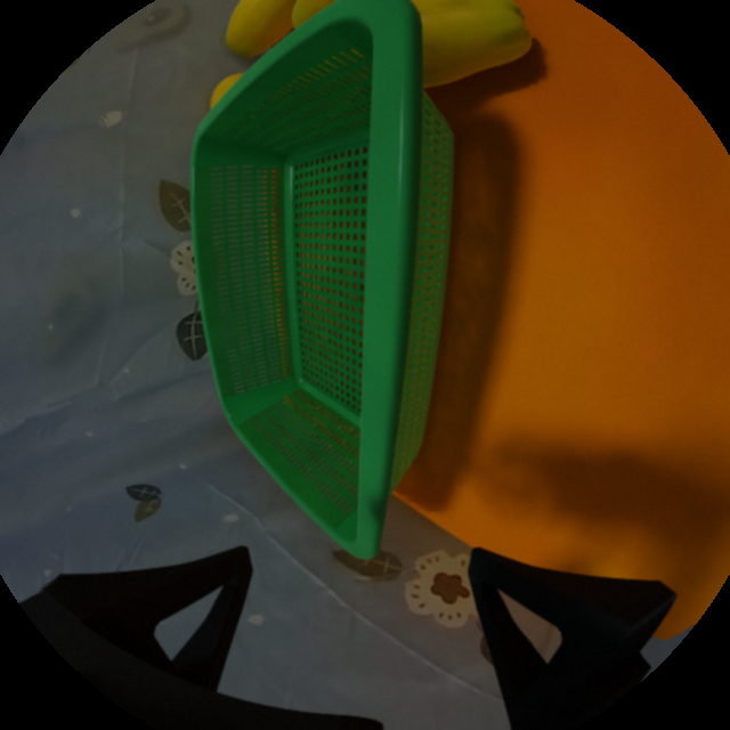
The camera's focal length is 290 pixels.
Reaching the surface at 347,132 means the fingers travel 0.01 m left, 0.26 m up and 0.09 m forward.
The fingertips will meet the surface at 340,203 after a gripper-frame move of 0.02 m left, 0.21 m up and 0.13 m forward.
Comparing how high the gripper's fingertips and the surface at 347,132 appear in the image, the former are lower.
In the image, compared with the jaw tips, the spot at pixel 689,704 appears lower.
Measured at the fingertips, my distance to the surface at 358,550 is 0.11 m.
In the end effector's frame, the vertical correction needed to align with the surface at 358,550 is 0.06 m down.
